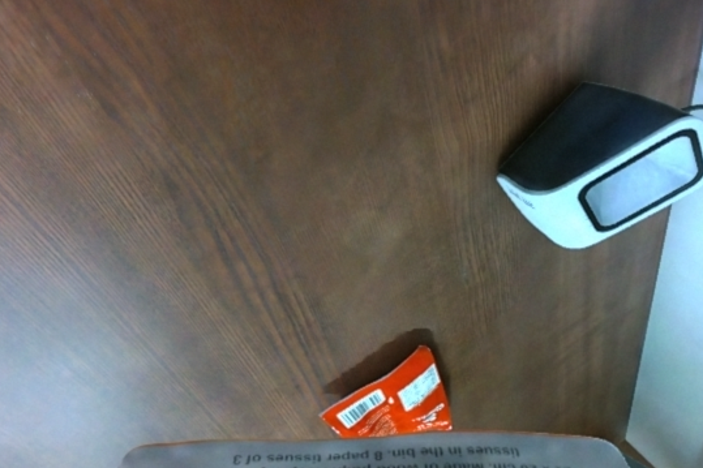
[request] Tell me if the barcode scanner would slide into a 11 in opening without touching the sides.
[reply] Yes
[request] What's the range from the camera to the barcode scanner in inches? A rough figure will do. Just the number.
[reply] 15
